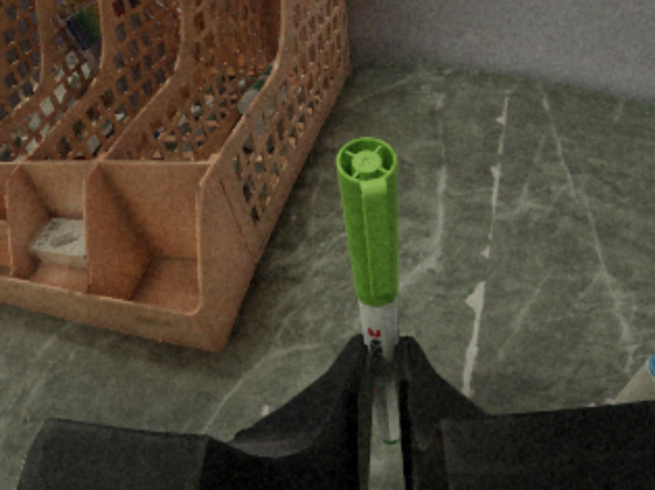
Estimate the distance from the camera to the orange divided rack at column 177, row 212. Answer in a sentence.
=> The camera depth at the orange divided rack at column 177, row 212 is 28.2 centimetres.
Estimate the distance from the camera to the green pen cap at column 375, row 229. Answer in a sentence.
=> The camera depth at the green pen cap at column 375, row 229 is 9.4 centimetres.
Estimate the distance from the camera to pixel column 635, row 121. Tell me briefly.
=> The camera depth at pixel column 635, row 121 is 37.5 centimetres.
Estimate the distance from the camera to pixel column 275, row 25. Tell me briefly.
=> The camera depth at pixel column 275, row 25 is 44.7 centimetres.
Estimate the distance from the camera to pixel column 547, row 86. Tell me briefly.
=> The camera depth at pixel column 547, row 86 is 42.3 centimetres.
